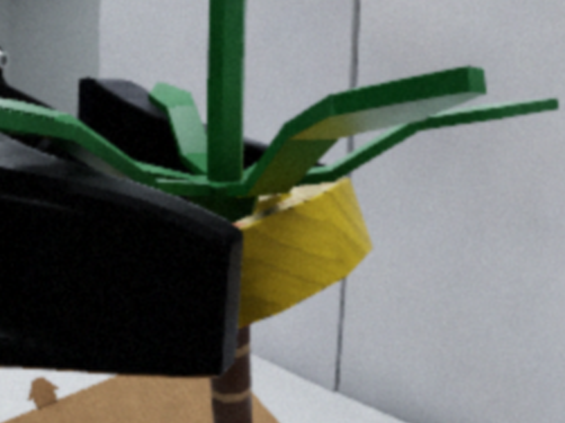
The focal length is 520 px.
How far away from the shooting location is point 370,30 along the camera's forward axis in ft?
1.254

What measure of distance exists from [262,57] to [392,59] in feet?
0.436

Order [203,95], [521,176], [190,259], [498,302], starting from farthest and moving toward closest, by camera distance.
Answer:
[203,95], [498,302], [521,176], [190,259]

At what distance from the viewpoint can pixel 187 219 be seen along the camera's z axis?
0.064m

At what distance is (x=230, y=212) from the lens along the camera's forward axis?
95mm

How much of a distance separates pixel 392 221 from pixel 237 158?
1.045 feet

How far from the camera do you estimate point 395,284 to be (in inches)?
16.08

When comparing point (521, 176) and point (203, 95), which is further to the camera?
point (203, 95)

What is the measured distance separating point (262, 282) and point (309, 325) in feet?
1.361

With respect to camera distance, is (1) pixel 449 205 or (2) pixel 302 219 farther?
(1) pixel 449 205

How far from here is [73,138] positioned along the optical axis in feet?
0.218

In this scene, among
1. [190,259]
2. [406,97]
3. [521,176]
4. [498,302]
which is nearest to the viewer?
[406,97]

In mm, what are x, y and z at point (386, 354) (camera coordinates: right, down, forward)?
(89, 122, 426)

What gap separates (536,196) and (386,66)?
0.148m

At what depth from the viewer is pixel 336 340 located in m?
0.458

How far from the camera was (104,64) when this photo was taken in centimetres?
64.4

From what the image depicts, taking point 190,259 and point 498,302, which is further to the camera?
point 498,302

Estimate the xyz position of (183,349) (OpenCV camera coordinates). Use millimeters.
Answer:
(-14, 18, 67)

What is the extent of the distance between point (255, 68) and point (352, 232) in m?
0.403

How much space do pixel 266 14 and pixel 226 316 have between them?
1.395 feet

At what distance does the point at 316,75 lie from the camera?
0.421 metres

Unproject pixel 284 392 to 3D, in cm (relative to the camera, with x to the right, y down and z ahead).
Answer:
(0.1, 17.2, 47.3)

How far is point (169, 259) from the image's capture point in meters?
0.065
